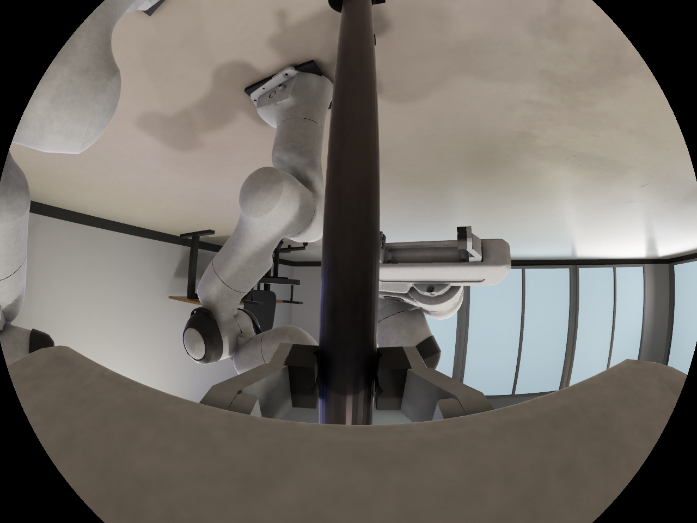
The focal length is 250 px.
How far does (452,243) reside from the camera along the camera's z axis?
262mm

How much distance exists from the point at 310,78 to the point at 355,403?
60.9 cm

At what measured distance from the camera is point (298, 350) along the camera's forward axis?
78 millimetres

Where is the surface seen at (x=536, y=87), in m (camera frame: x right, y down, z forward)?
(0.475, -0.440, 0.382)

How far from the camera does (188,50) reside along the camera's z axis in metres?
0.323

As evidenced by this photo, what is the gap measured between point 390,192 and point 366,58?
1182 mm

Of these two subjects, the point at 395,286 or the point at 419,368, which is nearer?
the point at 419,368

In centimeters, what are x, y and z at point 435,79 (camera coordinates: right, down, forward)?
(21.2, -44.1, 45.7)

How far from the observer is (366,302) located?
76 mm

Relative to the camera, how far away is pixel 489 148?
714 millimetres

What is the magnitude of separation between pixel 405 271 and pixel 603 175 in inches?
47.61

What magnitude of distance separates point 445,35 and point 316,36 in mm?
263

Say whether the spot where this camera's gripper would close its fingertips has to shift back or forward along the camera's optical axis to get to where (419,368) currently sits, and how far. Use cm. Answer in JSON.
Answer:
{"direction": "back", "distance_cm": 2.0}

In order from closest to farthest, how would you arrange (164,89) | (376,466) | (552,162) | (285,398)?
(376,466), (285,398), (164,89), (552,162)

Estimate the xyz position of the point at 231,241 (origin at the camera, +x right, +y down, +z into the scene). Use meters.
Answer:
(-0.233, -0.039, 0.450)

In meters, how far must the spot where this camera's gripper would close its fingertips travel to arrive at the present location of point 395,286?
0.256

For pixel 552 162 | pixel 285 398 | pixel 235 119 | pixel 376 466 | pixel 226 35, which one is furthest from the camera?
pixel 552 162

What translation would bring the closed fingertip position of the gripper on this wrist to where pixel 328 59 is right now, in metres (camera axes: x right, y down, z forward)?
(-0.044, -0.492, 0.333)

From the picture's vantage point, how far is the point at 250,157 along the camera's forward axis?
87.6 cm

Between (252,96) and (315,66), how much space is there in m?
0.192

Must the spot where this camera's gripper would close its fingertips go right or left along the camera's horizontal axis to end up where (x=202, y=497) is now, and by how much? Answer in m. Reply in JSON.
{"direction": "left", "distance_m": 0.019}

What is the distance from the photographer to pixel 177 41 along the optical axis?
0.288 m

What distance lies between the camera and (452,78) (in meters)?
0.443

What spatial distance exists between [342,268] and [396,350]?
0.112 ft

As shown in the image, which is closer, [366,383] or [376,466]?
[376,466]

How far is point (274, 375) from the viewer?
2.49 inches
